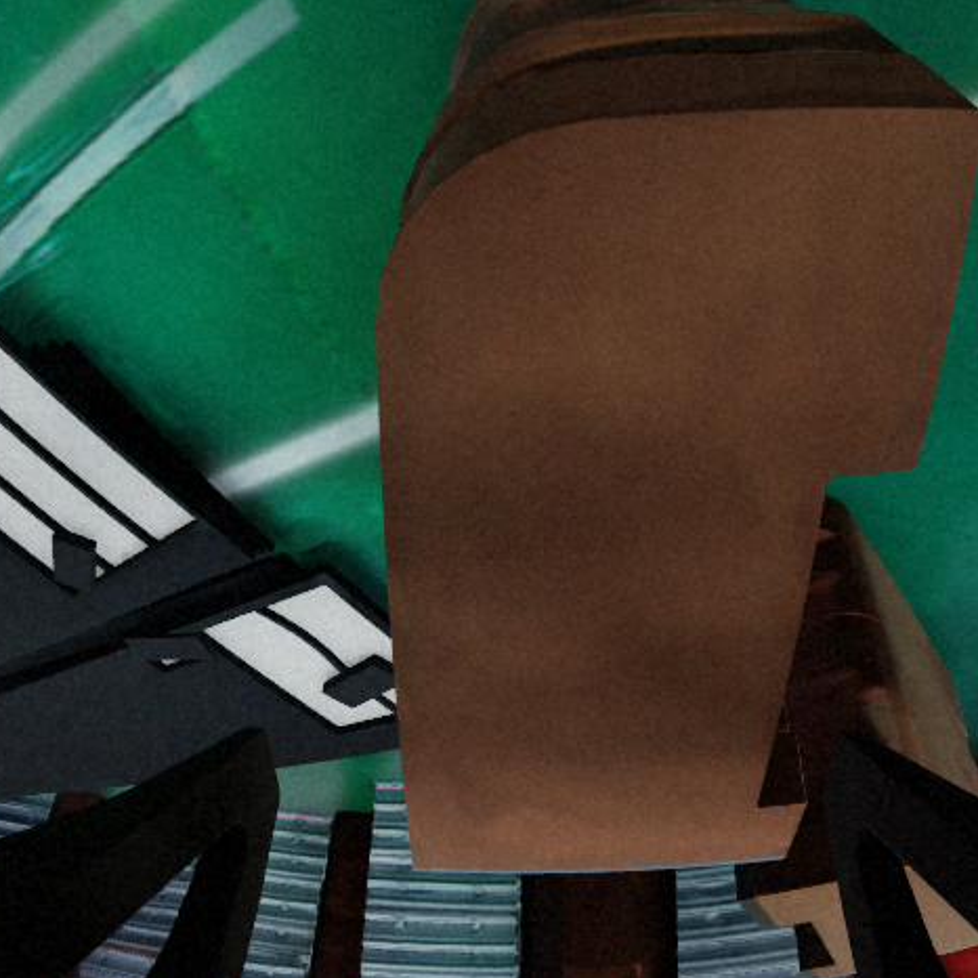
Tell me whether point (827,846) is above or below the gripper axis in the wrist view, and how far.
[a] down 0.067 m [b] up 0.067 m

[a]

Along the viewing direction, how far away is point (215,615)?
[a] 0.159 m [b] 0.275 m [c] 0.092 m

[b]

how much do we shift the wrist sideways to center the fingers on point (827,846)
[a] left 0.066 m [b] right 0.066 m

[b]

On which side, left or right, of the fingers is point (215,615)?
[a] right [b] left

[b]

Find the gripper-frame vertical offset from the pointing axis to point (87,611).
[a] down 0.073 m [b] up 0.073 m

[a]

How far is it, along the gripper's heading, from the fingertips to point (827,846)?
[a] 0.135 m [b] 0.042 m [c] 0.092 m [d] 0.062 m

[b]

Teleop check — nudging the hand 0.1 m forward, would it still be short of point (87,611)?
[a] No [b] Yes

[b]

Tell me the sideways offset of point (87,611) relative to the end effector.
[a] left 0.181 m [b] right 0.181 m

[a]

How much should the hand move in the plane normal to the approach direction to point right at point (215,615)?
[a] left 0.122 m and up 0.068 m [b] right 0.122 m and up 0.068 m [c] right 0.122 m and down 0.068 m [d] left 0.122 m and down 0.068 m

[d]

